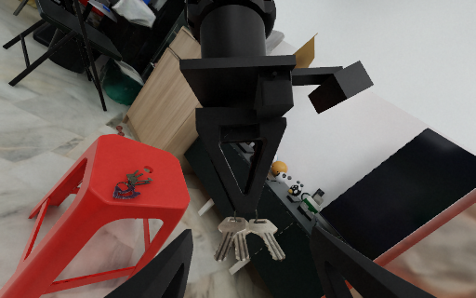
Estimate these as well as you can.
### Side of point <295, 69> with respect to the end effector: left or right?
right

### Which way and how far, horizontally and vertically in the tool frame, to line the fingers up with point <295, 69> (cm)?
4.0 right, then 9.4 up

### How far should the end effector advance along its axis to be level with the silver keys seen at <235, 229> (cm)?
2.6

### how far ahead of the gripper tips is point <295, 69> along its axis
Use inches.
3.1

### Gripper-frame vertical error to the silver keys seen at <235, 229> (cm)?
2.1 down

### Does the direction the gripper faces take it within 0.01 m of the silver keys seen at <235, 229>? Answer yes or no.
No

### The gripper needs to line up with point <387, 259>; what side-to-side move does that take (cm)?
16.7 right

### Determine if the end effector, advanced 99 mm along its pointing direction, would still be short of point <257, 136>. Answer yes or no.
No

